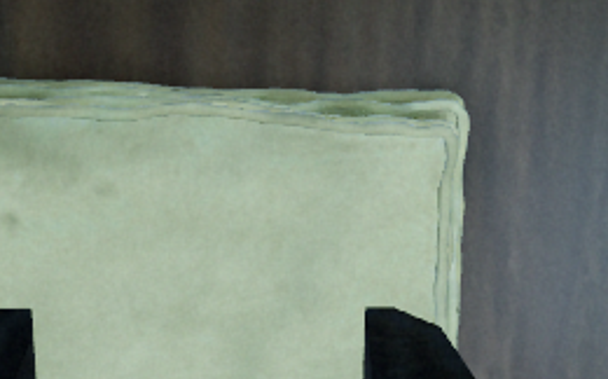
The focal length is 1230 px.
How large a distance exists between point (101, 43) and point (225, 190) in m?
0.036

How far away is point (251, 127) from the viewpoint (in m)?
0.226

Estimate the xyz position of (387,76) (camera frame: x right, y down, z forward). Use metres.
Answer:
(0.015, -0.021, 0.228)

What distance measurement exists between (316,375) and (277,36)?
68 millimetres

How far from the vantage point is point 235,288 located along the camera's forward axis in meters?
0.234

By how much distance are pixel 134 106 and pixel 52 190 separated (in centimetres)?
2.2

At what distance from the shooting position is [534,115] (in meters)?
0.231

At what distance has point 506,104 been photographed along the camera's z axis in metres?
0.230

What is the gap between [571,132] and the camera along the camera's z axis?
232 millimetres

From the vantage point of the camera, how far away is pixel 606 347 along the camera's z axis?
0.248m

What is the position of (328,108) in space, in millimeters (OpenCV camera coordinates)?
(5, -15, 228)

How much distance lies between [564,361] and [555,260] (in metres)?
0.023

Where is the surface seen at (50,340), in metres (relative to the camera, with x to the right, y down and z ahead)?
(-0.050, 0.030, 0.241)

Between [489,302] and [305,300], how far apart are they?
39 mm

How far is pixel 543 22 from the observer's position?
0.224m

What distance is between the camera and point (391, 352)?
6.48 inches

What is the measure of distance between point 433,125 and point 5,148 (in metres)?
0.079

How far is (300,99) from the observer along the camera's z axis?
22.9 cm
